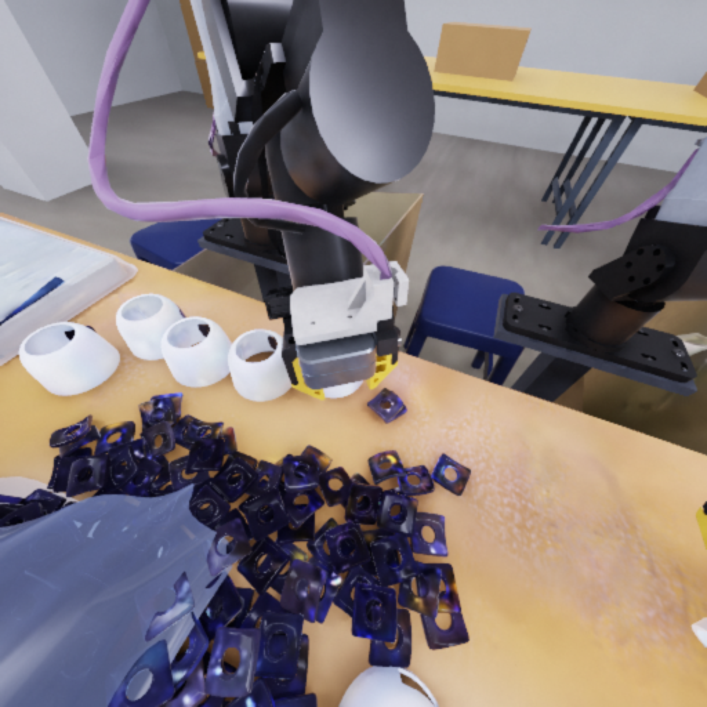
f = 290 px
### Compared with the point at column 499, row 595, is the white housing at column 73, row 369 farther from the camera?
yes

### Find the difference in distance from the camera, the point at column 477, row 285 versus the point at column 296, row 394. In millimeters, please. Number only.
587

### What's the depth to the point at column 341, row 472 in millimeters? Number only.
243

